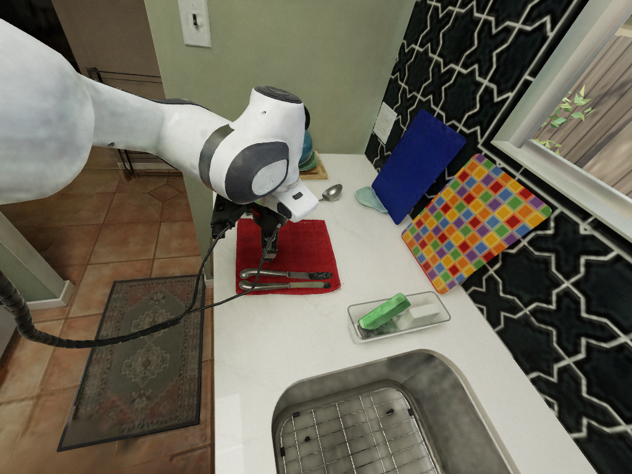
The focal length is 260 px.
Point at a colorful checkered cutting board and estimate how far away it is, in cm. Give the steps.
Location: (479, 210)
Endpoints: (446, 185), (497, 254)
Size in the image = √((497 - 446)² + (254 - 185)²) = 86 px
Real size ≈ 22.7 cm
Depth = focal length · real size / size in the image = 260 · 22.7 / 86 = 68.6 cm
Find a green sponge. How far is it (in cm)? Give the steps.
Location: (366, 322)
Endpoints: (362, 327), (406, 298)
Size in the image = √((406 - 362)² + (327 - 298)²) = 53 px
Real size ≈ 10.2 cm
Depth = focal length · real size / size in the image = 260 · 10.2 / 53 = 50.0 cm
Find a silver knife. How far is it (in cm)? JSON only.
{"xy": [297, 284], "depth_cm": 63.2}
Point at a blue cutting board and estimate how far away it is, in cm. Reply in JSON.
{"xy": [436, 144], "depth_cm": 75.9}
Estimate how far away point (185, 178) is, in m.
1.047
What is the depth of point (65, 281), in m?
1.397
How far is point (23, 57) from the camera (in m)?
0.130
